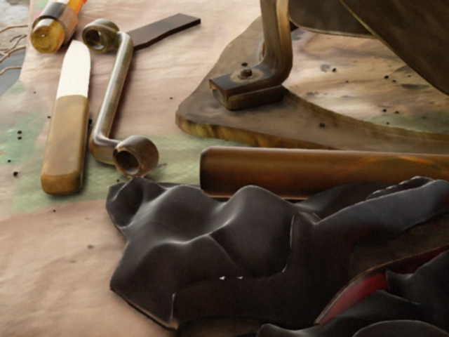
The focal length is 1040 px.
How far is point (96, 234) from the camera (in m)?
0.46
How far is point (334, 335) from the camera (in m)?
0.35
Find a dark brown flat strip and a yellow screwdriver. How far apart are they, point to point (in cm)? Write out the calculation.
Dark brown flat strip: pixel (149, 38), depth ≈ 65.9 cm
Yellow screwdriver: pixel (44, 31), depth ≈ 64.5 cm
Difference in the image plane ≈ 6.4 cm
Depth difference = 65.9 - 64.5 = 1.4 cm
Total distance = √(difference in the image plane² + depth difference²) = √(6.4² + 1.4²) = 6.6 cm
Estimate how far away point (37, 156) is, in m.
0.53
